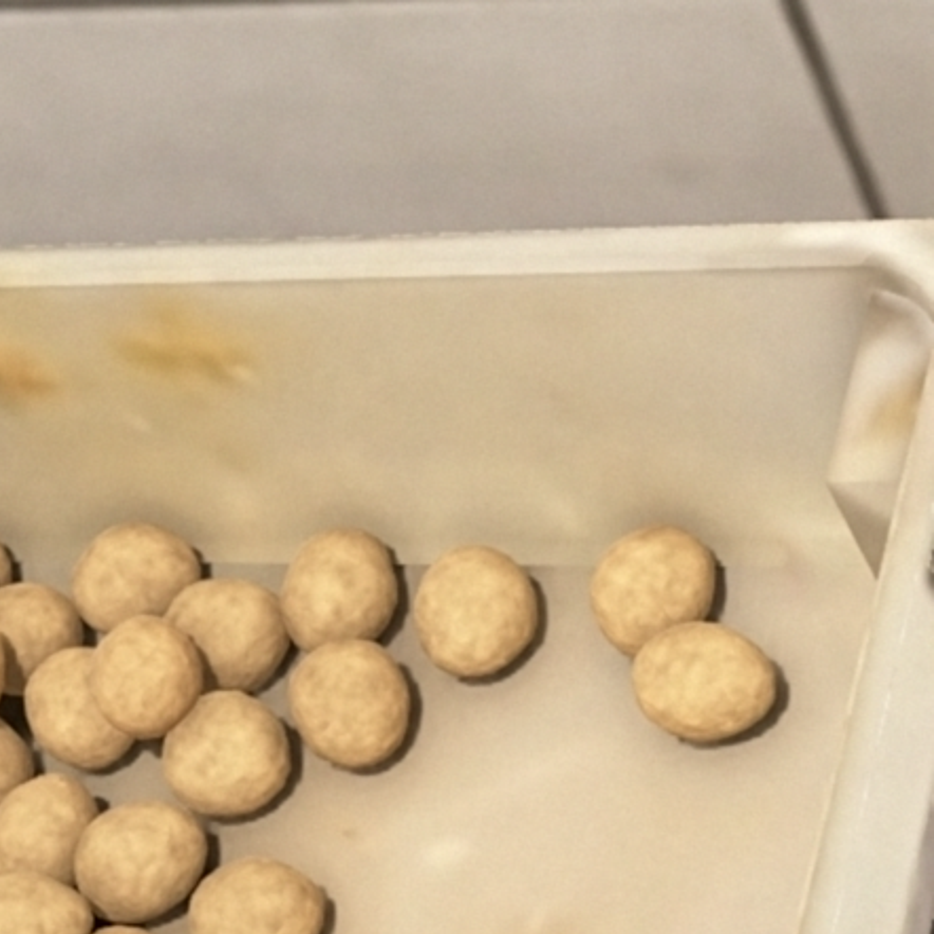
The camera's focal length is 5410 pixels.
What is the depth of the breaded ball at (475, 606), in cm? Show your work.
Physical span ≈ 2.9 cm
Endpoints: (475, 545), (475, 675)
Apparent span = 675 - 545 = 130 px
Depth = focal length * physical span / apparent span = 5410 * 2.9 / 130 = 120.7 cm
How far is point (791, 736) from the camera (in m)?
1.185
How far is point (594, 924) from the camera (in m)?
1.179
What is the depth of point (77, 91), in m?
1.355
